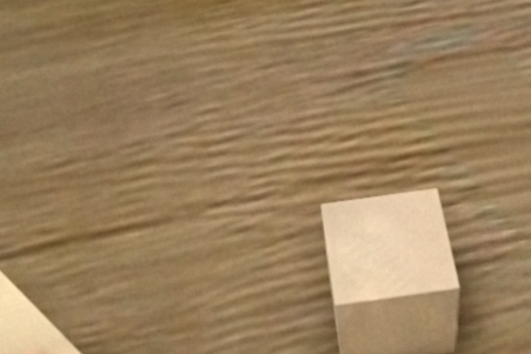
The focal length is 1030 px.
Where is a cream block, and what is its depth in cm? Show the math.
Position in the image: (398, 285)
Edges: (330, 286), (455, 269)
Span in the image = √((455 − 330)² + (286 − 269)²) = 126 px
Real span ≈ 2.9 cm
Distance from the camera = focal length × real span / span in the image = 1030 × 2.9 / 126 = 23.7 cm
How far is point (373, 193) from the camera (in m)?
0.291
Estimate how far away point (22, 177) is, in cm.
29.7
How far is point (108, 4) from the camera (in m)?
0.342
